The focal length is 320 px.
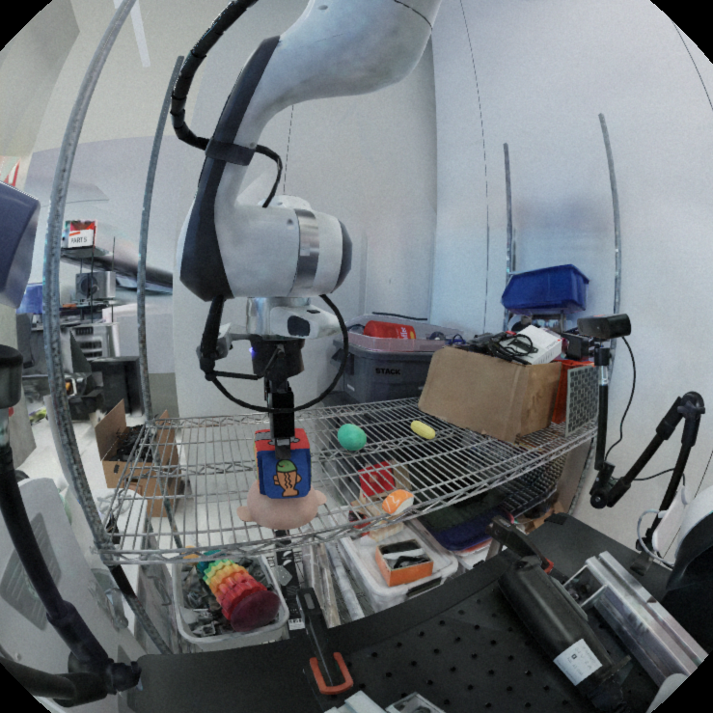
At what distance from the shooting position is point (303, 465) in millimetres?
425

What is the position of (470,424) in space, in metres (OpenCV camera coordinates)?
(0.315, 0.186, 0.835)

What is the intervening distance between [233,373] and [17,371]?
238 mm

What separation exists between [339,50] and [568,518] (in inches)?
25.07

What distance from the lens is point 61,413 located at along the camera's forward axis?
0.865 feet

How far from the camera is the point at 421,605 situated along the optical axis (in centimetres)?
26.7

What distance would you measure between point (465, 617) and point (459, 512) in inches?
32.54

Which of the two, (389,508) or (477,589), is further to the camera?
(389,508)

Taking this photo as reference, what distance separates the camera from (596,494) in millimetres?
353

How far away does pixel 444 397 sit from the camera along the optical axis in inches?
37.02

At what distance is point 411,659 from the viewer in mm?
191

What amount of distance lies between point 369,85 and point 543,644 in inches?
19.79

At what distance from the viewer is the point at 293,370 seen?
41.5 cm

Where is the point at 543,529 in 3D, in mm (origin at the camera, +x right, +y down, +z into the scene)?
(280, 257, 374)

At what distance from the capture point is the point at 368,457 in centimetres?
132.2

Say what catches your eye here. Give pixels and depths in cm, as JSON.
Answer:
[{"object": "blue plastic bin", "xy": [531, 286], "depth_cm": 101.0}, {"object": "cube", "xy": [283, 483], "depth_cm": 41.0}, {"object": "cardboard box", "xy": [451, 391], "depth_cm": 92.8}, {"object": "small orange open box", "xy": [397, 574], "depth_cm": 72.8}, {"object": "orange sushi toy", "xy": [392, 503], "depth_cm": 48.7}]

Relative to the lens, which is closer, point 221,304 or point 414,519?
point 221,304

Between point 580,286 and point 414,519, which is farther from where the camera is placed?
point 414,519
